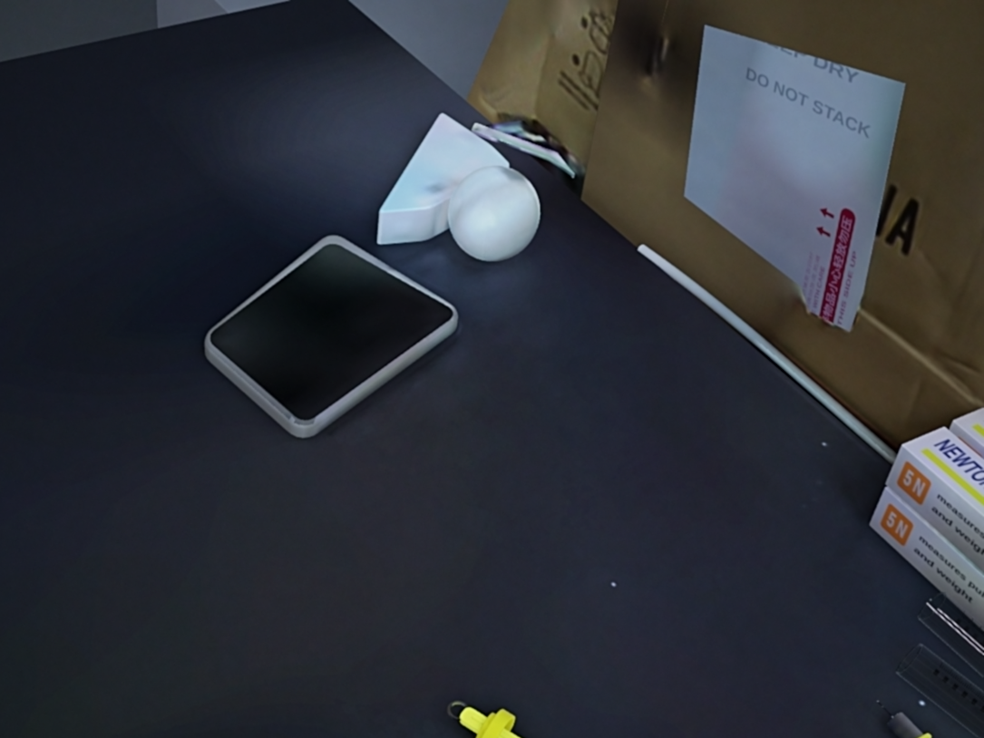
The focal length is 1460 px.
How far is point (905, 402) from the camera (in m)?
0.832
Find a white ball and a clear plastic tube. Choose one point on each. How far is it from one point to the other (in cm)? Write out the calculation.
White ball: at (509, 221), depth: about 90.7 cm
Clear plastic tube: at (929, 676), depth: about 70.1 cm
Gap across the image: about 31.1 cm
Depth gap = 90.7 - 70.1 = 20.6 cm
Total distance = sqrt(gap across the image^2 + depth gap^2) = sqrt(31.1^2 + 20.6^2) = 37.3 cm
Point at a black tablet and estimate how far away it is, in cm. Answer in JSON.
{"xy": [294, 320], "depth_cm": 87.0}
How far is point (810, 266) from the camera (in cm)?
86.0
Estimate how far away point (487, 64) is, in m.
1.115
